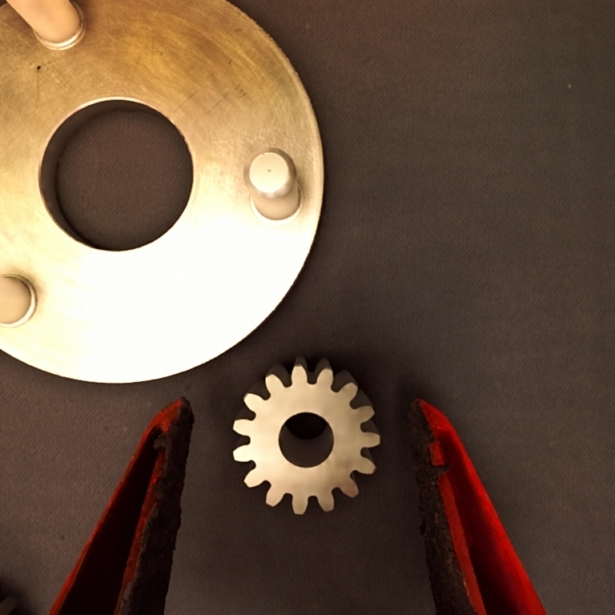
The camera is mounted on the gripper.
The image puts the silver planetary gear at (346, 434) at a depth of 0.113 metres.
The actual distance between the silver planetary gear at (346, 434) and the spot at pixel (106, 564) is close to 0.063 metres.
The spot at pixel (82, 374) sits 0.130 metres from the camera.
